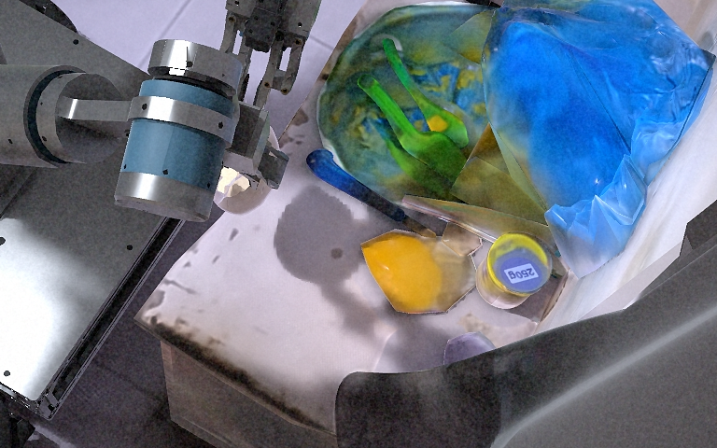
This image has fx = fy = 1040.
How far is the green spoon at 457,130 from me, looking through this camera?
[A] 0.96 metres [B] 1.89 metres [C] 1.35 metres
C
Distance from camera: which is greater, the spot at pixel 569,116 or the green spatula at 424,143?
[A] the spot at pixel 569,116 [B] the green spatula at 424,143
B
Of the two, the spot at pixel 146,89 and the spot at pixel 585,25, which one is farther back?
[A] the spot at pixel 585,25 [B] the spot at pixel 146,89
A
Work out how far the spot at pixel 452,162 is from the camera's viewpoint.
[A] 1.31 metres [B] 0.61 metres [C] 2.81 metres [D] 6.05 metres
A
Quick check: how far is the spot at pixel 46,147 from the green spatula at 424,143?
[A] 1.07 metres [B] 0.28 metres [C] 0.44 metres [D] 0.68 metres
D
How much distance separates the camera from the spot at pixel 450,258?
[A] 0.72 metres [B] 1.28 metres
B
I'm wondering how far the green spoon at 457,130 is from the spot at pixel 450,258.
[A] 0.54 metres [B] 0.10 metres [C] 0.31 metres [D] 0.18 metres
D
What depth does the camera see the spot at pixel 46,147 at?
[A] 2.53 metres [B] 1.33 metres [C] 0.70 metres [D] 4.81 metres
C
